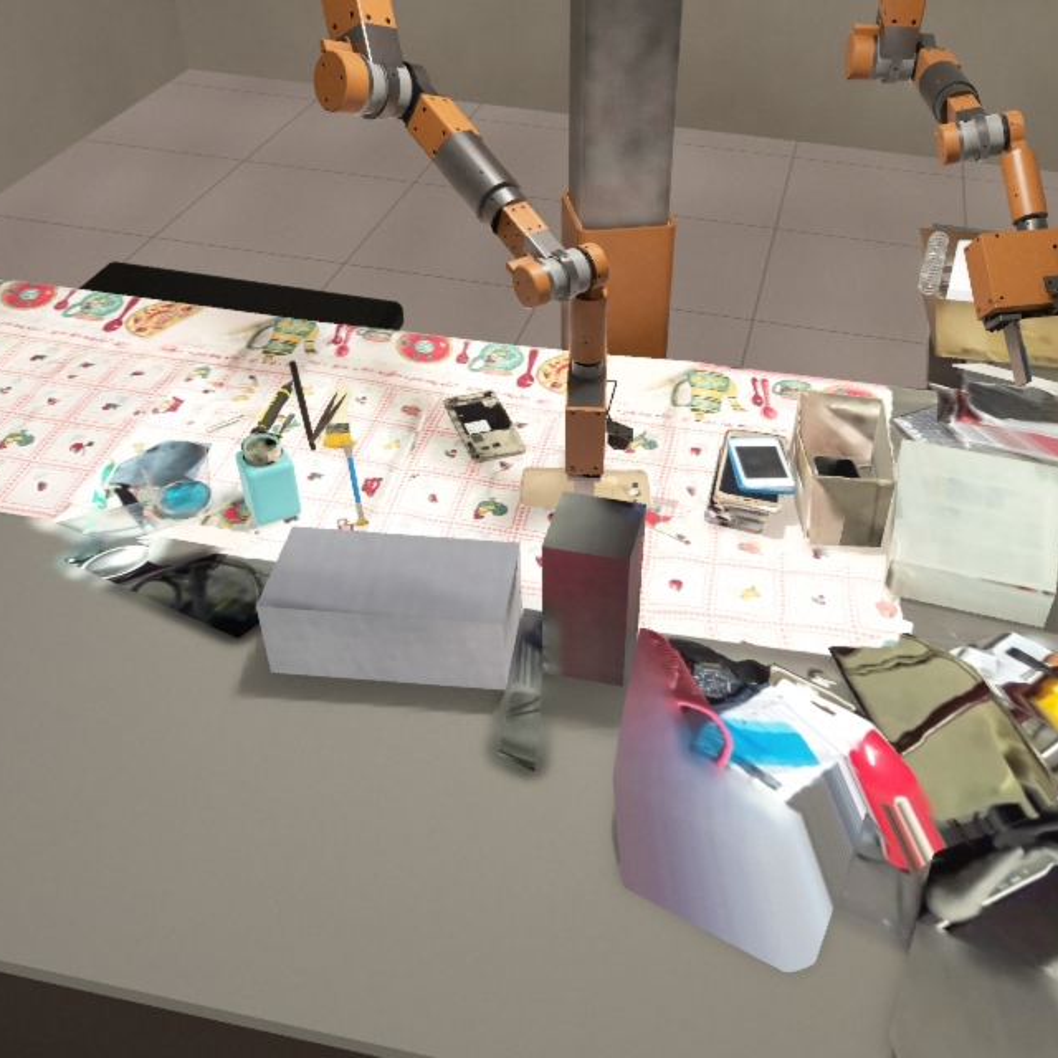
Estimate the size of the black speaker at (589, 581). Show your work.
Real span ≈ 18.8 cm
Endpoints: (584, 679), (595, 496)
Span in pixels = √((595 − 584)² + (679 − 496)²) = 183 px
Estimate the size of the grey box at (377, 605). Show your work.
Real span ≈ 25.3 cm
Endpoints: (259, 597), (520, 616)
Span in pixels = √((520 − 259)² + (616 − 597)²) = 262 px
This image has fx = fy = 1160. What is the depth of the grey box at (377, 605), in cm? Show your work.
Distance = focal length × real span ÷ span in pixels = 1160 × 25.3 ÷ 262 = 112.0 cm
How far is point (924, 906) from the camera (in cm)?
97.6
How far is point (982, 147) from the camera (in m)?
1.336
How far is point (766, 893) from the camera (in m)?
0.959
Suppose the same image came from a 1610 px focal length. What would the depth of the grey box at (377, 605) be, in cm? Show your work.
Distance = focal length × real span ÷ span in pixels = 1610 × 25.3 ÷ 262 = 155.5 cm
